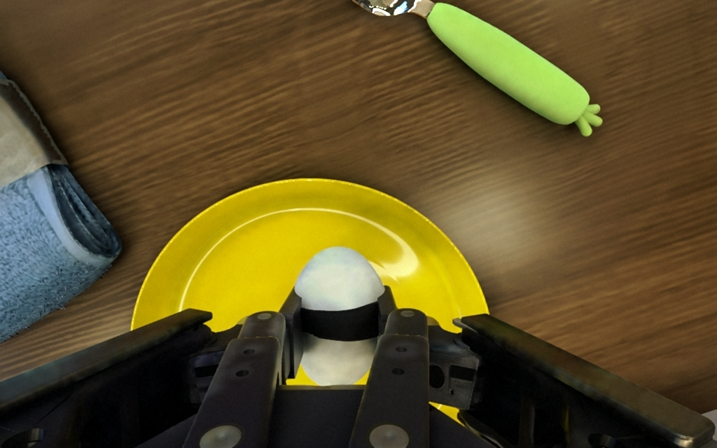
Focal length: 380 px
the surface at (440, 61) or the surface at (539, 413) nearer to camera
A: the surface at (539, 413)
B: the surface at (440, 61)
A: the surface at (539, 413)
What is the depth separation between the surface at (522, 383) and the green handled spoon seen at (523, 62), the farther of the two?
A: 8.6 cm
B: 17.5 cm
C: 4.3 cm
A: 8.6 cm
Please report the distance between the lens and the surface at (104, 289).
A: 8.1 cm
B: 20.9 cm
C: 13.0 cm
B: 20.9 cm
